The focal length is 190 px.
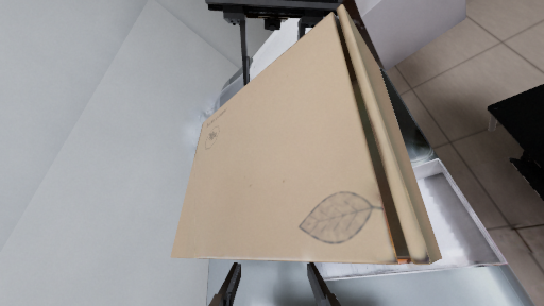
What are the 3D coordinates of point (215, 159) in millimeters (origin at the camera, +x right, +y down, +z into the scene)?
(-70, 9, 237)

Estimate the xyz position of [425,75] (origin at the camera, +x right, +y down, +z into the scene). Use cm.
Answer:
(96.3, -48.3, 120.8)

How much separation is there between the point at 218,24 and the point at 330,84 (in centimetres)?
153.0

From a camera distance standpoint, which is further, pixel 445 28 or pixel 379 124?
pixel 445 28

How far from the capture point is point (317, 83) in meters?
0.155

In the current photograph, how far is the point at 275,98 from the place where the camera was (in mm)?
191

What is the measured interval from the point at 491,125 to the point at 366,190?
3.624 ft

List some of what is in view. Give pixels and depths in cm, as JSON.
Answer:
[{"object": "brown cardboard carton", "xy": [336, 160], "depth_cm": 11.5}]

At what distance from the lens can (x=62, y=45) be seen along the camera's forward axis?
0.562 meters

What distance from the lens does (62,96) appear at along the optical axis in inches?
20.12

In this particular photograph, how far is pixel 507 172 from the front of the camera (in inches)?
33.21

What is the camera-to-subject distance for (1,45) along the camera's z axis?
1.523 ft

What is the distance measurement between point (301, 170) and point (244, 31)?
210 mm

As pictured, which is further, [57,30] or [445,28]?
[445,28]

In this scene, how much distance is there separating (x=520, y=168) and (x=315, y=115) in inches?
42.92

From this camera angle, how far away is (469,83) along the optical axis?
41.20 inches

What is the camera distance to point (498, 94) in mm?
952

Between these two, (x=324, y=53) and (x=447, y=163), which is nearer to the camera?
(x=324, y=53)
